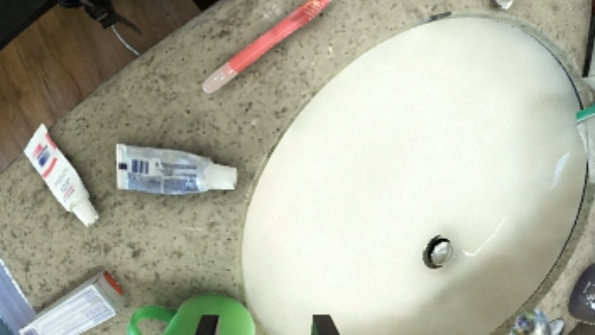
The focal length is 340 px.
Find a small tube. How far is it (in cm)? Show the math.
Pixel: (178, 170)
Edges: (160, 192), (165, 149)
Size in the image = √((165 − 160)² + (192 − 149)²) = 43 px
Actual size ≈ 3.4 cm
Distance from the camera = focal length × actual size / size in the image = 340 × 3.4 / 43 = 26.9 cm
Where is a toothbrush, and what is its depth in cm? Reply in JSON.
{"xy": [208, 87], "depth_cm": 24.8}
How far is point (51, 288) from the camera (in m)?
0.278
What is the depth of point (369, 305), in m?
0.389
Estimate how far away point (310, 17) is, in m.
0.240
